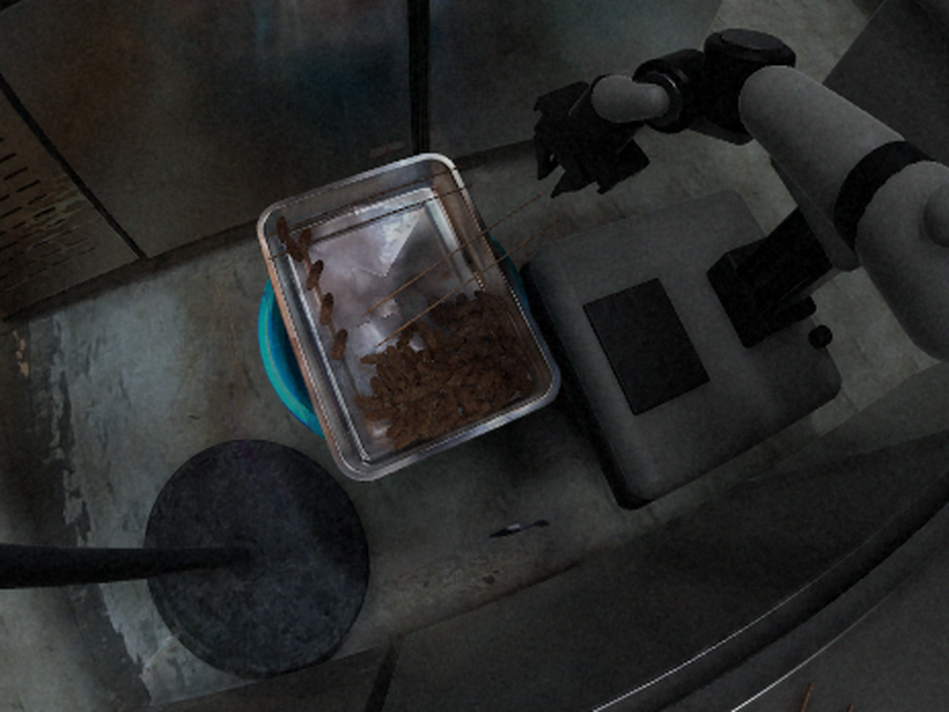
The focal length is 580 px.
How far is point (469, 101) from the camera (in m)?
0.971
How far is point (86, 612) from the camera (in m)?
0.737
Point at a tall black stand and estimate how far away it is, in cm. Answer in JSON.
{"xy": [242, 559], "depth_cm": 76.5}
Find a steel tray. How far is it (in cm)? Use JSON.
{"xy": [455, 219], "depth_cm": 81.3}
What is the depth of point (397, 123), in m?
0.945
